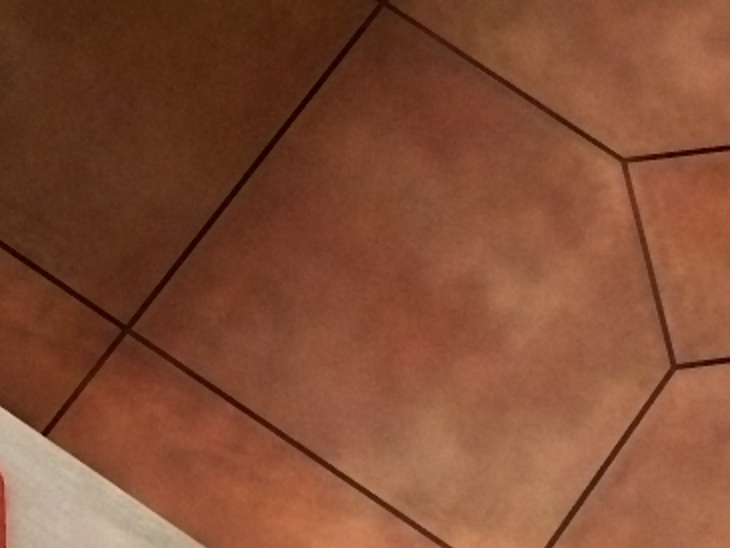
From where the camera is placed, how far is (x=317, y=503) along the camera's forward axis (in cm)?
276.8

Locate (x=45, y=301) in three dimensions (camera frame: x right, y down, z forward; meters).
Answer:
(-0.247, 0.021, 2.805)

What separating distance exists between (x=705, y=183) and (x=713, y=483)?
0.259 m

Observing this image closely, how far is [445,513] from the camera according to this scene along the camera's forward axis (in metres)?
2.779

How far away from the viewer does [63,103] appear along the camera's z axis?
9.440ft

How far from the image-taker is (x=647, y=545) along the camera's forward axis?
2792 mm

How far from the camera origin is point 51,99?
2.877 meters

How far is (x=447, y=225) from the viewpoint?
2.881 m

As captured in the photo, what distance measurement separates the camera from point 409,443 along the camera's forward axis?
2.799 m

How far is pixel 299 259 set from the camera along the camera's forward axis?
2.850 meters

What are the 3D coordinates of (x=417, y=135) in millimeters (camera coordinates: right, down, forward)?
(42, -111, 2910)

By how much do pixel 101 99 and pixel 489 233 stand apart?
0.325 m

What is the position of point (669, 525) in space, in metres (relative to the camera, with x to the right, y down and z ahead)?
(0.234, 0.193, 2.801)

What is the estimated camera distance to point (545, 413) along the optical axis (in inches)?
111.24
